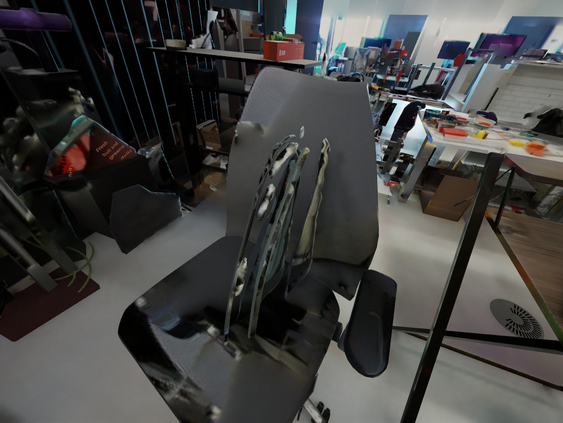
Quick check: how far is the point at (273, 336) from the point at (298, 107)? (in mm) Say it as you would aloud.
Five hundred eighty-three millimetres
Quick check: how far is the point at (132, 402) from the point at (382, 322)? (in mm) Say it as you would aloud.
Nine hundred thirty-three millimetres
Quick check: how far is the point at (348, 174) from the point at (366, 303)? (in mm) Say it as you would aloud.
Two hundred eighty-five millimetres
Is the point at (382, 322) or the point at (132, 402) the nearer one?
The point at (382, 322)
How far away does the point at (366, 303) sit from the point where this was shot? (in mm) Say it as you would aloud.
Four hundred thirty-five millimetres
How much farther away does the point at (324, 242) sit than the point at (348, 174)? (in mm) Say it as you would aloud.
One hundred thirty millimetres
